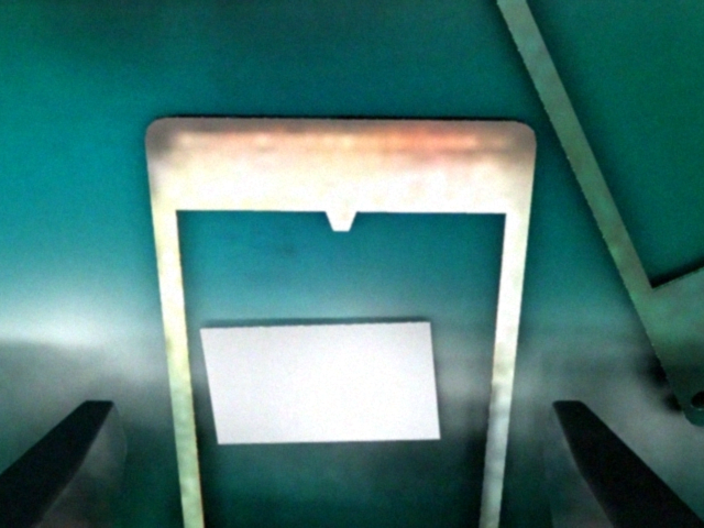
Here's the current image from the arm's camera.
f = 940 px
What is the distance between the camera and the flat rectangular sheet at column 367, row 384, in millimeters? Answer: 135mm
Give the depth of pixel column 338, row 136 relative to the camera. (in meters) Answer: 0.118m
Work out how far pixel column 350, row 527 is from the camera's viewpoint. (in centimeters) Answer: 15.1cm
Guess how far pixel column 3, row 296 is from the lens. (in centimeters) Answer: 13.2cm
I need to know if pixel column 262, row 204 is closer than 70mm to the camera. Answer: no
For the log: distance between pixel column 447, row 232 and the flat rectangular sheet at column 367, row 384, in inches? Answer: 1.0in
